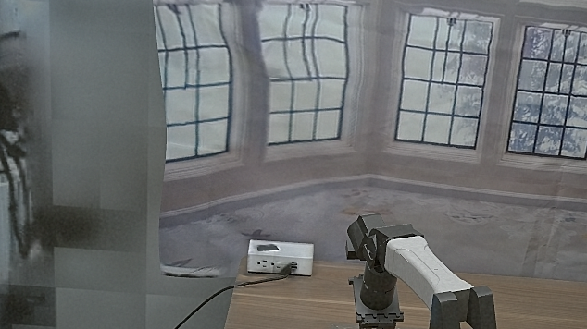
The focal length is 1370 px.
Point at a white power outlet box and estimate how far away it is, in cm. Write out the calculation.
Pixel: (271, 263)
Edge pixels: (248, 256), (312, 260)
Span in pixels = √((312 - 248)² + (260 - 256)²) = 64 px
Physical span ≈ 13.8 cm
Distance from the camera = focal length · physical span / span in pixels = 1370 · 13.8 / 64 = 295.4 cm
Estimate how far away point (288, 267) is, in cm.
292.6
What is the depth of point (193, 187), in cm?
291.5
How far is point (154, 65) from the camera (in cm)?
357.2
